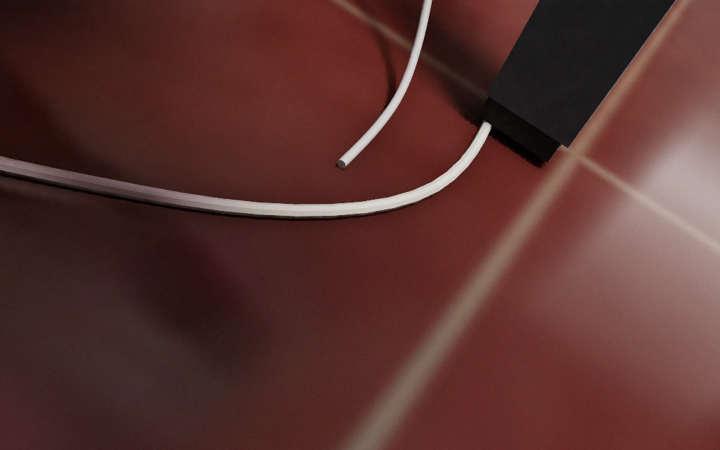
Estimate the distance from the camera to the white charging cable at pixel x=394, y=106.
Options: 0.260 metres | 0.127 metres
0.260 metres
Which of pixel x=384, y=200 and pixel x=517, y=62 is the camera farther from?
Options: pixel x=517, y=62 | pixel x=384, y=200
pixel x=517, y=62
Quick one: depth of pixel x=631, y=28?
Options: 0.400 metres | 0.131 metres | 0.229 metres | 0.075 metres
0.229 metres
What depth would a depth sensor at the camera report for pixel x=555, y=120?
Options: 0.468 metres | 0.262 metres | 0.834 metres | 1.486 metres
0.262 metres
